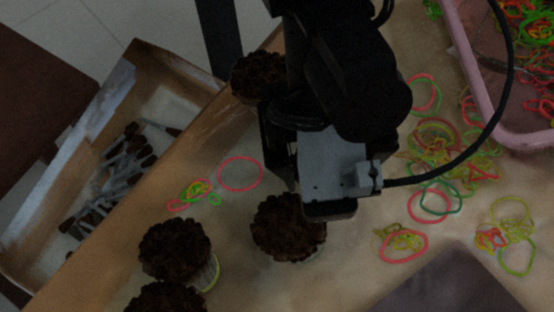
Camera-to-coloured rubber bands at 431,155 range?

0.764 metres.

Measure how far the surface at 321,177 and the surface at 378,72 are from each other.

0.124 metres.

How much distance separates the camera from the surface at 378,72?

0.515 metres.

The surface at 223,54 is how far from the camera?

1.334 metres.

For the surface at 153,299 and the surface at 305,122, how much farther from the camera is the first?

0.115 metres.

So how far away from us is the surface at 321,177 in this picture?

0.613 metres.

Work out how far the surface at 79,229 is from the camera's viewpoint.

0.951 metres.

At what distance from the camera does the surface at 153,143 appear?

0.975 metres.

